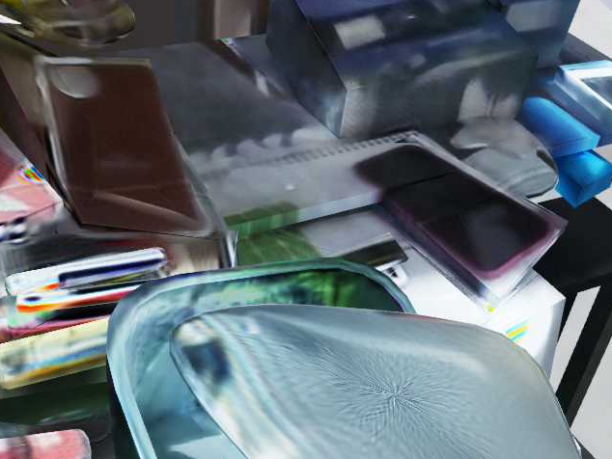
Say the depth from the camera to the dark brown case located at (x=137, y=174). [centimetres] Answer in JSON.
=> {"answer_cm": 51.8}
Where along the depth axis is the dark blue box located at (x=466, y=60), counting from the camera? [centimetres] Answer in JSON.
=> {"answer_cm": 75.3}
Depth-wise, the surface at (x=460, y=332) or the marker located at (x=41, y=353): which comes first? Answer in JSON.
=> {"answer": "surface at (x=460, y=332)"}
